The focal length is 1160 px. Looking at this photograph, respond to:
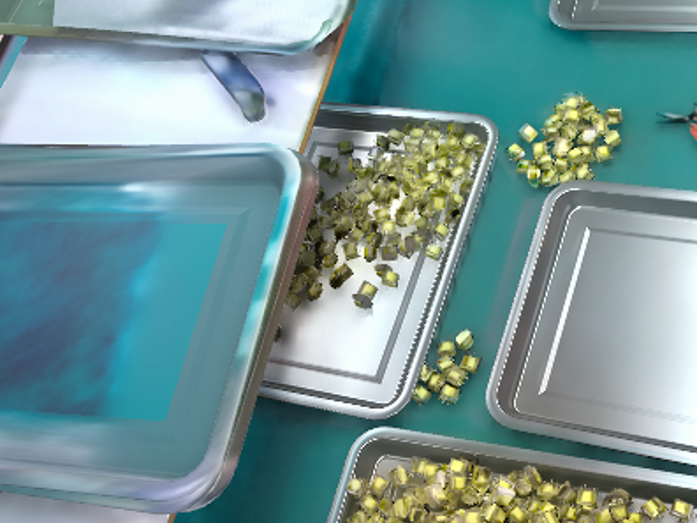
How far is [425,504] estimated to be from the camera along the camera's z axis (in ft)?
3.62

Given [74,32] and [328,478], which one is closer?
[74,32]

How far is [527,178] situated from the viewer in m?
1.27

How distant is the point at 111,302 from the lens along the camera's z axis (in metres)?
0.88

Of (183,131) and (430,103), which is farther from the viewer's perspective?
(430,103)

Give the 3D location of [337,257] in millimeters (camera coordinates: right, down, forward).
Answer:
(-13, -4, 1275)

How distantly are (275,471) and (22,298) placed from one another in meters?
0.37

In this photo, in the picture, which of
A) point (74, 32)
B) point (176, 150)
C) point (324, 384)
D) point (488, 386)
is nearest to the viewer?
point (176, 150)

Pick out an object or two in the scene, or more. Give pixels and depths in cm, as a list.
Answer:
- steel tray (669, 294): 113.8 cm
- blue-grey strip (219, 62): 97.8 cm

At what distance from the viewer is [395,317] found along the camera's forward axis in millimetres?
1226

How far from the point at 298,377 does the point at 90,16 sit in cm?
42.8

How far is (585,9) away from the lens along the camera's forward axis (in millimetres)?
1369

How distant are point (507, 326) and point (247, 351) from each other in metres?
0.43

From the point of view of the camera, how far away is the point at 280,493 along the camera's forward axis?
1.16 metres

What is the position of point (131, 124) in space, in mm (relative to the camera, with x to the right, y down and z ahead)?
(-186, -117, 994)

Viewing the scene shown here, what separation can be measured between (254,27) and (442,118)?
1.318 ft

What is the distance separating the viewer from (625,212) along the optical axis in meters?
1.20

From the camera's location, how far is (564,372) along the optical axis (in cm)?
113.0
